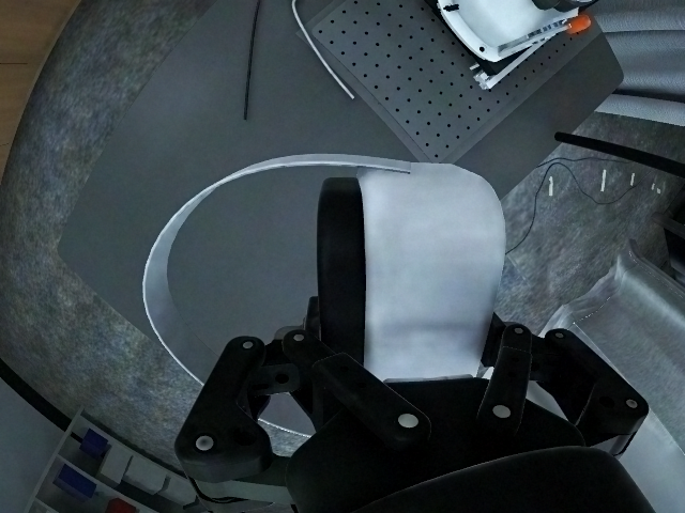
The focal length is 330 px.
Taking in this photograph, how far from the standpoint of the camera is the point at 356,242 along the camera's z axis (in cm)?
12.1

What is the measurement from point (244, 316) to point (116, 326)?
4.821 ft

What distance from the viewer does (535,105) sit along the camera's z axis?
49.6 centimetres

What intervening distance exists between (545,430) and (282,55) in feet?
1.821

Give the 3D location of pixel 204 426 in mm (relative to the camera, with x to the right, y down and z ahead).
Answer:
(-35, 43, 71)

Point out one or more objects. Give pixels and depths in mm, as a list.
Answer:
- headset [437, 274]: 117 mm

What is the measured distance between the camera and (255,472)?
2.65 inches

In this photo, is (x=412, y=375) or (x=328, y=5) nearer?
(x=412, y=375)

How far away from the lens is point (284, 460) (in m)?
0.073

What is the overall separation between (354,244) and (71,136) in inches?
68.35

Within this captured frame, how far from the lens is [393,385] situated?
0.095 meters

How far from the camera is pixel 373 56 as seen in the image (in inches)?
17.78

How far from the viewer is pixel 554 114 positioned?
0.503 metres

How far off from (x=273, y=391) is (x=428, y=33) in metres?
0.545

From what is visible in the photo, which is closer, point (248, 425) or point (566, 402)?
point (248, 425)

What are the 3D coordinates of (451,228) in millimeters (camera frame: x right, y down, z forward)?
(39, -10, 114)

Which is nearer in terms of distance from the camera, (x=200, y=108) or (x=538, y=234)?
(x=200, y=108)

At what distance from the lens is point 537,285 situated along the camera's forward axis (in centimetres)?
158.1
